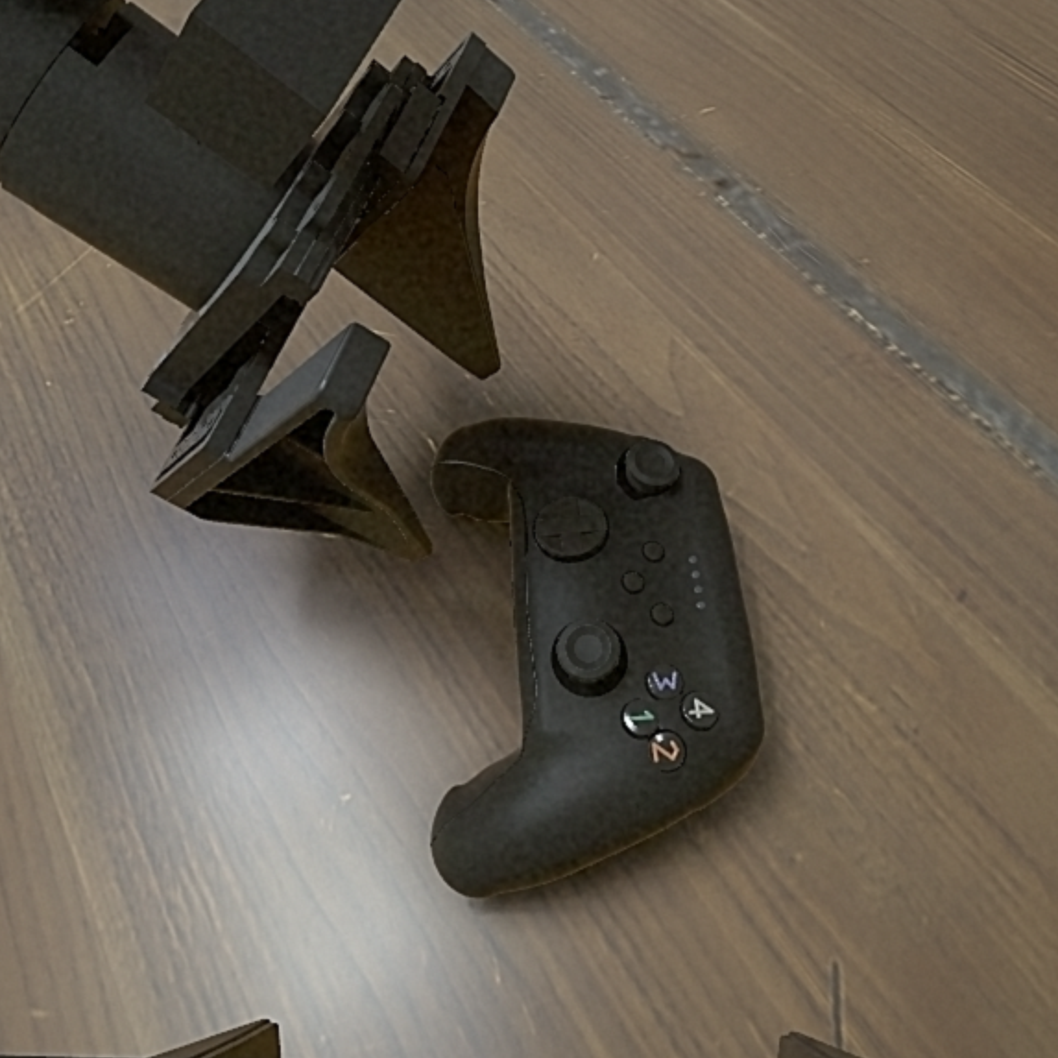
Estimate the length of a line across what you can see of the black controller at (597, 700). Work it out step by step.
Real size ≈ 13.4 cm
Edge pixels: (597, 426), (597, 862)
Apparent size = 862 − 426 = 436 px
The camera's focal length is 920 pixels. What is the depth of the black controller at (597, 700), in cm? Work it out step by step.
Depth = focal length × real size / apparent size = 920 × 13.4 / 436 = 28.3 cm
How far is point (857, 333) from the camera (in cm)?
39.1
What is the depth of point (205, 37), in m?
0.145
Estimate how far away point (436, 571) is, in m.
0.337
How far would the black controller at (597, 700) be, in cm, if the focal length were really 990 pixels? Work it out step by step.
Depth = focal length × real size / apparent size = 990 × 13.4 / 436 = 30.4 cm
